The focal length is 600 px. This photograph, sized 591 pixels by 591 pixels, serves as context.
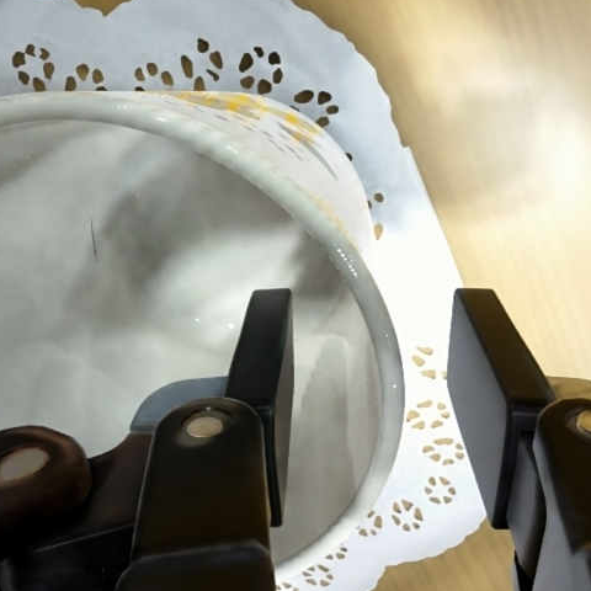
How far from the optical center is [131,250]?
178 mm

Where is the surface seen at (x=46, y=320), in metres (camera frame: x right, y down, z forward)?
(-0.060, 0.006, 0.148)

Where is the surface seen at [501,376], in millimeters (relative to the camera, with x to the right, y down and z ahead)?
(28, 11, 81)

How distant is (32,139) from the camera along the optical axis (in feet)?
0.349

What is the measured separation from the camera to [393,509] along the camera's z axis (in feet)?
0.718

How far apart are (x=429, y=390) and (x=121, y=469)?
0.139 meters

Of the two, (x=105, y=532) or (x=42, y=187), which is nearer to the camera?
(x=105, y=532)

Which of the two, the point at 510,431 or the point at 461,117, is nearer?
the point at 510,431

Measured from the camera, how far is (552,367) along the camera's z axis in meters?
0.184

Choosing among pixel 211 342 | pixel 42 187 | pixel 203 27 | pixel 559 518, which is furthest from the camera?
pixel 211 342

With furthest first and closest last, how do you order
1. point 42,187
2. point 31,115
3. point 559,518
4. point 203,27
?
point 203,27
point 42,187
point 31,115
point 559,518

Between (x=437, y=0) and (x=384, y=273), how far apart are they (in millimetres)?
76

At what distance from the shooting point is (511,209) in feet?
0.543

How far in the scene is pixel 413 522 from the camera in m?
0.220

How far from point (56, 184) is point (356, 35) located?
0.273ft

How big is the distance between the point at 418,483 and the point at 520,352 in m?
0.137

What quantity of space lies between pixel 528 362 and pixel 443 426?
12.1 centimetres

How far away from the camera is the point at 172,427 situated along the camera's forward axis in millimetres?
69

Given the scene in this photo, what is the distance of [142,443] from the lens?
76mm

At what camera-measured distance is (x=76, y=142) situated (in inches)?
4.97

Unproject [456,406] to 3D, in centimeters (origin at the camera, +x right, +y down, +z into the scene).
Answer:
(2.9, 2.0, 10.6)

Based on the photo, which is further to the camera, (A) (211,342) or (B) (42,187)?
(A) (211,342)

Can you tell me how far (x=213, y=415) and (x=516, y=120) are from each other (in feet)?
0.407
